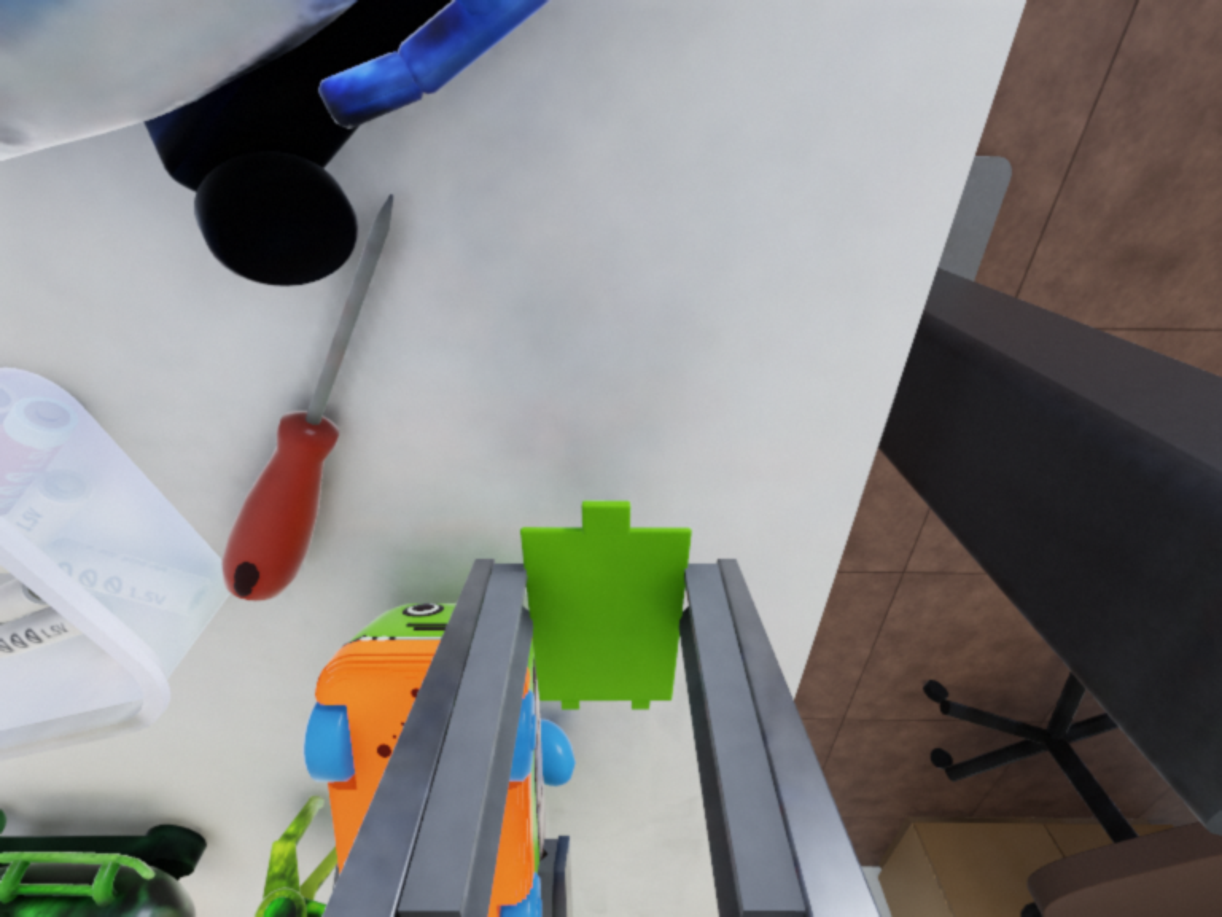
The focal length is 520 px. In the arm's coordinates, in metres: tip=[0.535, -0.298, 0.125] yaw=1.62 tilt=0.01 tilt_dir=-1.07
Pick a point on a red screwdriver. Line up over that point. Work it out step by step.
Red screwdriver: pixel (293, 497)
Spot straight below the gripper: (608, 454)
Offset right in the picture: about -0.097 m
Offset up in the picture: about -0.006 m
Picture right, in the arm's axes = (cos(yaw), sin(yaw)) = (cos(1.62), sin(1.62)) = (-0.049, 0.999)
Picture up, in the arm's axes = (-sin(yaw), cos(yaw)) = (-0.999, -0.049)
Move = offset right * picture right + offset up * picture up = -0.097 * (-0.049, 0.999) + (-0.006) * (-0.999, -0.049) = (0.011, -0.097) m
New position = tip + move = (0.535, -0.298) + (0.011, -0.097) = (0.546, -0.395) m
Length of the move = sqrt(0.011^2 + (-0.097)^2) = 0.098 m
Already lined up (within 0.02 m)? 0.098 >= 0.02, so no
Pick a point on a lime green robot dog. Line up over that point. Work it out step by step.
Lime green robot dog: pixel (304, 905)
Spot straight below the gripper: (608, 454)
Offset right in the picture: about -0.143 m
Offset up in the picture: about -0.222 m
Picture right, in the arm's axes = (cos(yaw), sin(yaw)) = (cos(1.62), sin(1.62)) = (-0.049, 0.999)
Picture up, in the arm's axes = (-sin(yaw), cos(yaw)) = (-0.999, -0.049)
Move = offset right * picture right + offset up * picture up = -0.143 * (-0.049, 0.999) + (-0.222) * (-0.999, -0.049) = (0.229, -0.132) m
New position = tip + move = (0.535, -0.298) + (0.229, -0.132) = (0.764, -0.430) m
Length of the move = sqrt(0.229^2 + (-0.132)^2) = 0.264 m
Already lined up (within 0.02 m)? 0.264 >= 0.02, so no
